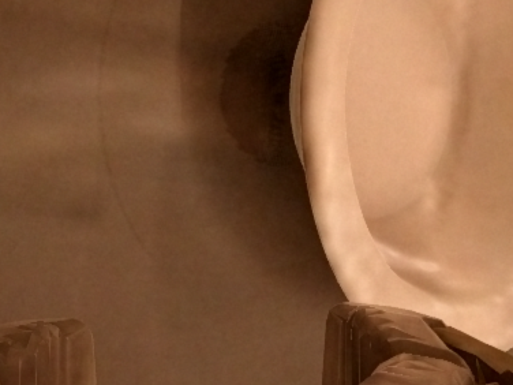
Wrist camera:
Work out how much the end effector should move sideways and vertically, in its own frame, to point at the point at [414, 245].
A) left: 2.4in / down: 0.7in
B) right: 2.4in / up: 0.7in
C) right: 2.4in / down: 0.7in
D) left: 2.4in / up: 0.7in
C) right: 2.4in / down: 0.7in
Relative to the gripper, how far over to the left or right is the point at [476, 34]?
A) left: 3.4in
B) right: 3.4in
B) right: 3.4in
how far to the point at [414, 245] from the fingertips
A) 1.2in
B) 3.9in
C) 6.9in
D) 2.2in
C) 6.9in
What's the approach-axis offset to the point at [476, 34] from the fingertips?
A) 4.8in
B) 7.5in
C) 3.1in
B) 7.5in
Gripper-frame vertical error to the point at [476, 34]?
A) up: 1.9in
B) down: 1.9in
A) up: 1.9in
